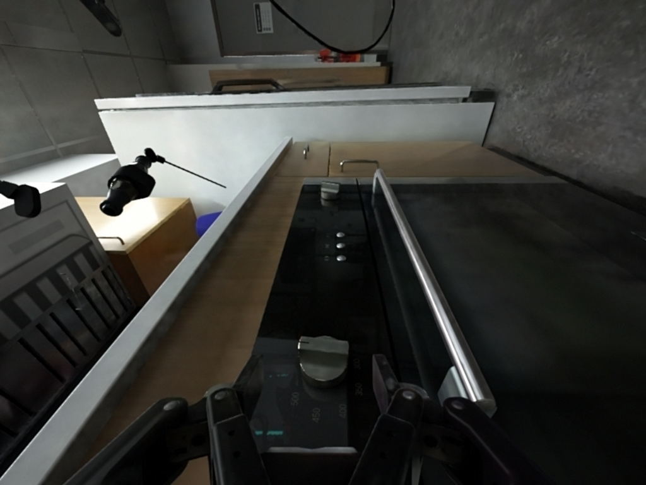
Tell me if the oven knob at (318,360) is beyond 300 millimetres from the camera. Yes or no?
No
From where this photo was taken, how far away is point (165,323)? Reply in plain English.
The distance from the camera to point (165,323) is 271 millimetres.
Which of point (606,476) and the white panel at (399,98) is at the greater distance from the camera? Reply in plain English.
Of point (606,476) and the white panel at (399,98), the one farther from the camera is the white panel at (399,98).
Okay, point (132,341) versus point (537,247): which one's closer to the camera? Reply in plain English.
In this photo, of point (132,341) and point (537,247), the one closer to the camera is point (132,341).
